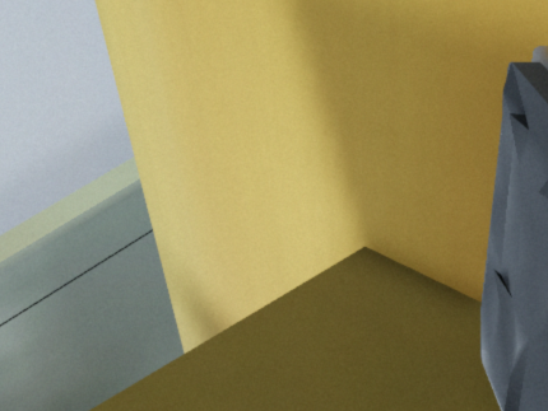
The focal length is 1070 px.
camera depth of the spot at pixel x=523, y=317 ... 69 mm
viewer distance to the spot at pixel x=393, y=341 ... 209 mm
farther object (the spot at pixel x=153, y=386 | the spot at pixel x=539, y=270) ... the spot at pixel x=153, y=386
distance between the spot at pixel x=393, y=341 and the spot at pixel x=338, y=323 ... 14 mm
